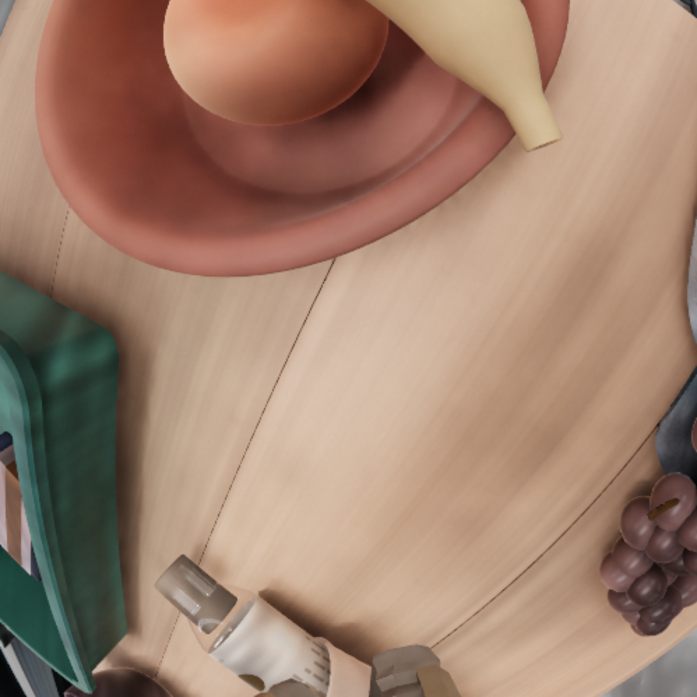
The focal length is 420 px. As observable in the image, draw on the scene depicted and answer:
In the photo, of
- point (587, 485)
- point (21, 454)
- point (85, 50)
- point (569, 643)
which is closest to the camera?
point (85, 50)

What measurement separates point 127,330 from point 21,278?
0.329 feet

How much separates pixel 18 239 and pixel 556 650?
41.4 centimetres

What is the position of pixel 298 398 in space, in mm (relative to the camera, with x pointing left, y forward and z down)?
(22, 181, 22)

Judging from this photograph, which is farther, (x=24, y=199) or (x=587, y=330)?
(x=24, y=199)

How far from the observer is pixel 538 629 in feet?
0.606

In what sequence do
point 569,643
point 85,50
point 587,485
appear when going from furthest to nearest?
point 569,643 → point 587,485 → point 85,50

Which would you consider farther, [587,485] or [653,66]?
[587,485]

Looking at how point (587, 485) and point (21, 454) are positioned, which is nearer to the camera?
point (21, 454)

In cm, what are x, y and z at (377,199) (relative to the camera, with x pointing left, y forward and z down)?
(-0.6, 8.8, -3.3)

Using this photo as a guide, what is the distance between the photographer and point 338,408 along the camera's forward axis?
178mm

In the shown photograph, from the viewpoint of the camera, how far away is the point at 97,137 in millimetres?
117

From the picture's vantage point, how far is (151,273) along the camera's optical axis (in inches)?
7.20

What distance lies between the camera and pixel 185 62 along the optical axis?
0.096 metres

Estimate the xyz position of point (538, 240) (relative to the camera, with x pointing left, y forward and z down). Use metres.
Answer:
(-0.069, 0.141, -0.040)

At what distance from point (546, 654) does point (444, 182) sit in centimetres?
26.2

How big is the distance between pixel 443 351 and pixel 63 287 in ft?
0.669

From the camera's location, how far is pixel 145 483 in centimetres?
22.2

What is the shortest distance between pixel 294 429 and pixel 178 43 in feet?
0.515

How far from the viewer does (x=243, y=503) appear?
206 millimetres

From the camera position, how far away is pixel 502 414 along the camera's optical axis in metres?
0.161

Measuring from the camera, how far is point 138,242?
0.104 metres

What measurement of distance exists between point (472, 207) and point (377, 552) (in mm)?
164
